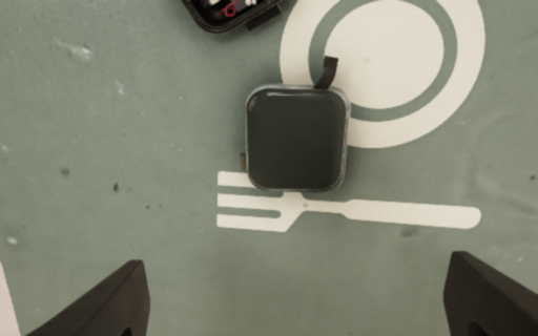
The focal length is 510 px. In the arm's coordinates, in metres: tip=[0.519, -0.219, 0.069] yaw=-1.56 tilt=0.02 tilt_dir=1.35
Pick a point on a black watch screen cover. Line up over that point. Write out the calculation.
Black watch screen cover: at (310, 122)
Going straight down, the gripper lands at: (292, 126)
Offset right in the image ≈ 0.007 m
Offset up in the image ≈ 0.002 m
Image right, in the arm's axes = (cos(yaw), sin(yaw)) = (cos(-1.56), sin(-1.56)) = (0.011, -1.000)
Image up, in the arm's axes = (-sin(yaw), cos(yaw)) = (1.000, 0.011)
Move = offset right × image right + offset up × image up = 0.007 × (0.011, -1.000) + 0.002 × (1.000, 0.011) = (0.002, -0.007) m
New position = tip + move = (0.519, -0.219) + (0.002, -0.007) = (0.521, -0.226) m
Distance to move = √(0.002² + (-0.007)²) = 0.007 m
Lined up before moving (within 0.02 m)? 0.007 < 0.02, so yes
